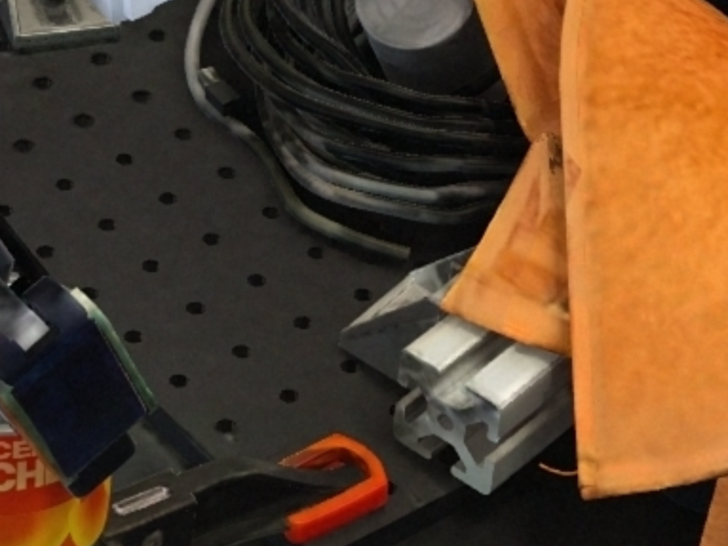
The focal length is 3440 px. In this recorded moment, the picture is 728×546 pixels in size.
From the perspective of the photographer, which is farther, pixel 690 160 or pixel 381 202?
pixel 381 202

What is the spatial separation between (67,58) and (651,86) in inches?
9.32

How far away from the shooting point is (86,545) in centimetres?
94.9

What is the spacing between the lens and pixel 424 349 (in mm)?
1072

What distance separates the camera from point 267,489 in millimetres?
1051

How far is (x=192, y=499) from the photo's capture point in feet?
3.367

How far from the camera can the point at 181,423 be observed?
1099 millimetres

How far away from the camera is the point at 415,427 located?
3.572 ft

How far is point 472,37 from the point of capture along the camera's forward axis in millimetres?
1174

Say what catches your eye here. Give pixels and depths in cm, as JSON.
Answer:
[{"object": "black orange clamp", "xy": [223, 507], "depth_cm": 104.6}, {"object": "black cable coil", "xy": [320, 124], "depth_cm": 119.4}, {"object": "orange cloth", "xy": [652, 120], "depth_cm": 110.1}]

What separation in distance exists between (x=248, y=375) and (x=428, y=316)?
0.067 metres

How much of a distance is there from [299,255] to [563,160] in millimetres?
112

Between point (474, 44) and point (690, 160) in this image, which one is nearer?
point (690, 160)

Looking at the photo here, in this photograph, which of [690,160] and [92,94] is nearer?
[690,160]

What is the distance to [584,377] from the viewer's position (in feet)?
3.461

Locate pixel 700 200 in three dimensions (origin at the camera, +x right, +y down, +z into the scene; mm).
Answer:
(105, -23, 1077)

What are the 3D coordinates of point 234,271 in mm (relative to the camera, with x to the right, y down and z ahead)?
(-43, -1, 1156)

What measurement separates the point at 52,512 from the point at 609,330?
0.214 meters
